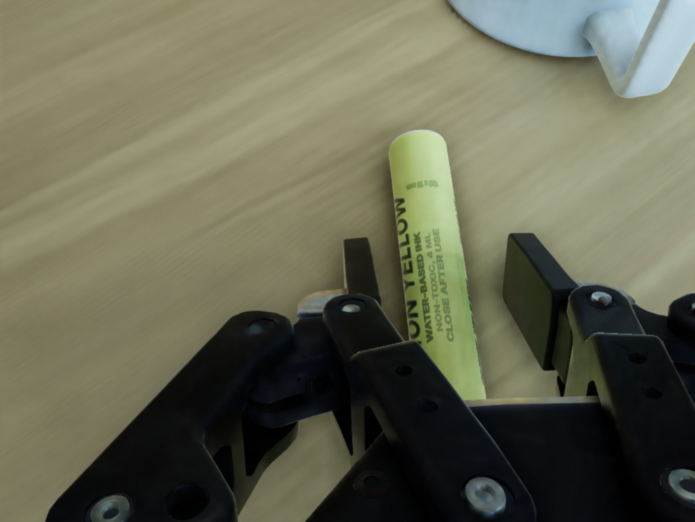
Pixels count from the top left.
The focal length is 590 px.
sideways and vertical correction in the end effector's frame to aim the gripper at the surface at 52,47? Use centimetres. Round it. Move 13 centimetres left and 5 centimetres up.
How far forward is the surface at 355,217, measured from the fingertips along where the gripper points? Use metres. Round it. 0.02 metres forward.
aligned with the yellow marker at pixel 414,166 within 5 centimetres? yes
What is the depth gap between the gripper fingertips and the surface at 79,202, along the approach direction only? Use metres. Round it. 0.03 metres.
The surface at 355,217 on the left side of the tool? yes
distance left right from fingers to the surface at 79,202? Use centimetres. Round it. Close to 11 centimetres left.
